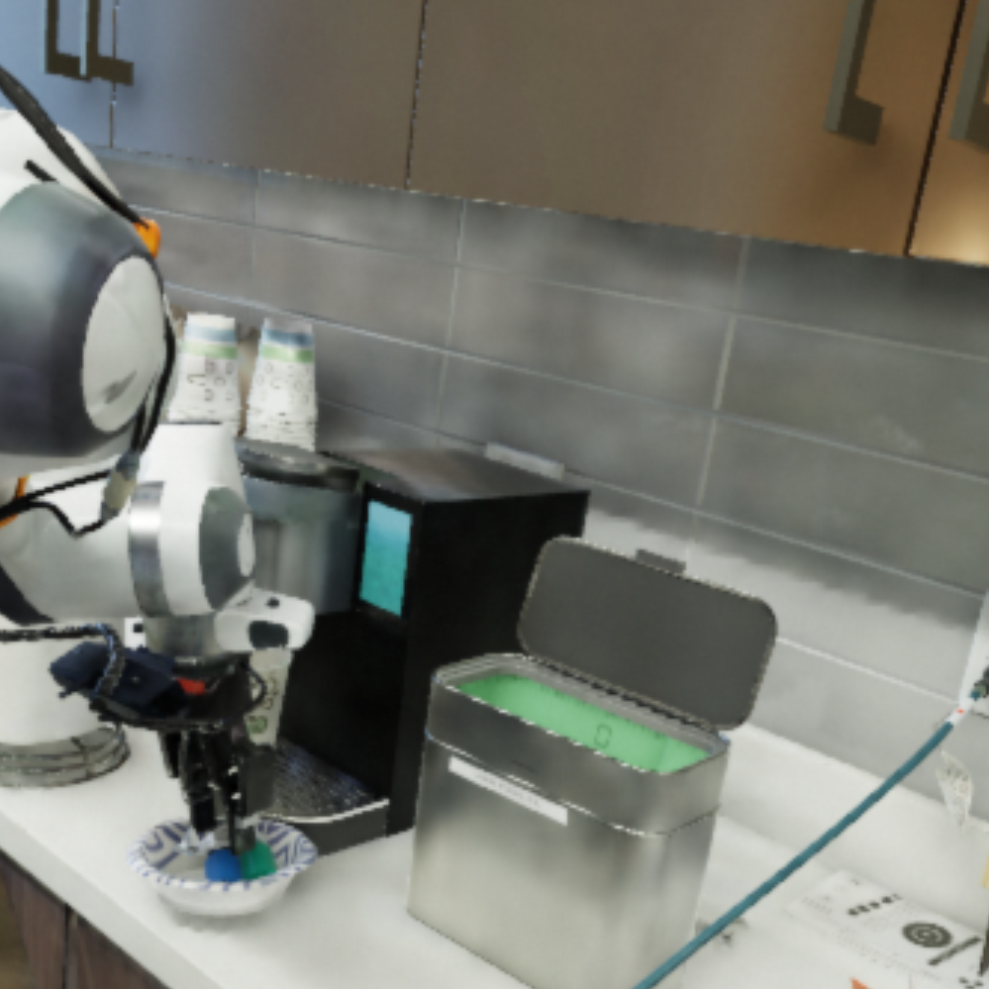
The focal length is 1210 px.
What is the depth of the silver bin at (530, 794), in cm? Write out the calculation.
True size ≈ 35.9 cm
Opposite edges: (514, 976), (635, 549)
Apparent size = √((635 - 514)² + (976 - 549)²) = 444 px
Depth = focal length × true size / apparent size = 1210 × 35.9 / 444 = 97.8 cm
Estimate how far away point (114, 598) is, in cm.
82.5
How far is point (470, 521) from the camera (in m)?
1.106
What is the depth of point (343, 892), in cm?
105.2
